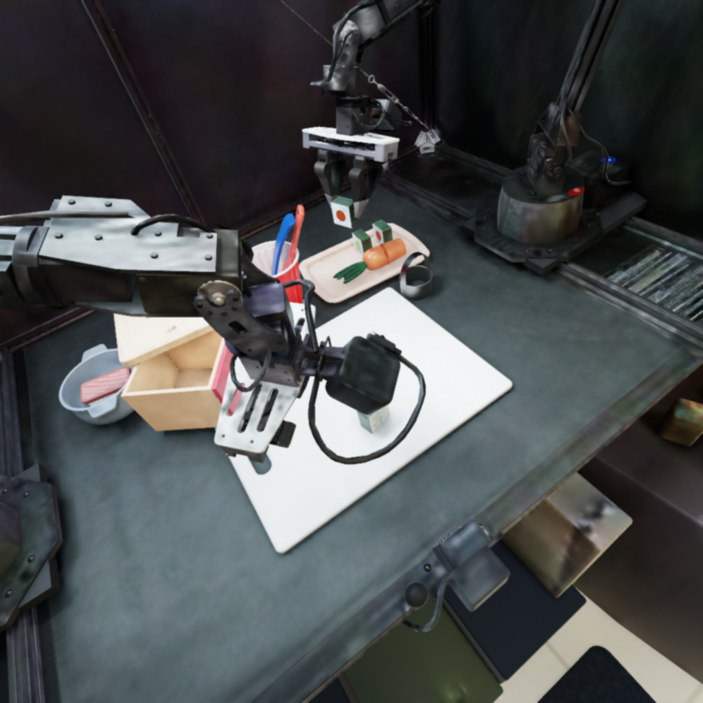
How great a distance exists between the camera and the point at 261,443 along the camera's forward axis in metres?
0.321

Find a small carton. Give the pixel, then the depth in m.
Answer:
(683, 421), 0.631 m

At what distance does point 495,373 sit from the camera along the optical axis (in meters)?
0.566

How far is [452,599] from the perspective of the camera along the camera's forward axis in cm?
90.6

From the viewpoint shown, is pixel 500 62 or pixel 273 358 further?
pixel 500 62

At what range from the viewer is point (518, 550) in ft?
2.999

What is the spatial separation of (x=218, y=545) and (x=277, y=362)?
28.8 centimetres

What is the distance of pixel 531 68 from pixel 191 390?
31.33 inches

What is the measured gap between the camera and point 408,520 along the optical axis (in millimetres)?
466

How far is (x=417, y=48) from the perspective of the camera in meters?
0.904

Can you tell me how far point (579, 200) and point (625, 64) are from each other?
0.232 meters

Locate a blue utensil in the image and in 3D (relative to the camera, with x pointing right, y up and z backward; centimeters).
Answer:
(283, 231), at (-10.2, 18.1, -62.5)

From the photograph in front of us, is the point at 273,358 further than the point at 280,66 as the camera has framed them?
No

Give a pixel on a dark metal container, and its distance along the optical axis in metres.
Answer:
[409, 274], 0.722 metres

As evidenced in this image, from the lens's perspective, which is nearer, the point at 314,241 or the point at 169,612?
the point at 169,612

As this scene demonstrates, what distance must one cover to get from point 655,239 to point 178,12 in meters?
0.851

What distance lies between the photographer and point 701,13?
556mm

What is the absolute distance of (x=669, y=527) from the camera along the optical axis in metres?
0.645

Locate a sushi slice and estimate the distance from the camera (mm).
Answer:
(341, 211), 648 mm

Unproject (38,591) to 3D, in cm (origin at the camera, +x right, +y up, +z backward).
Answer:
(-34.0, -26.0, -45.1)

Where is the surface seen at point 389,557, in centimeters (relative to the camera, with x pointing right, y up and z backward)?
(4.1, -22.1, -44.4)
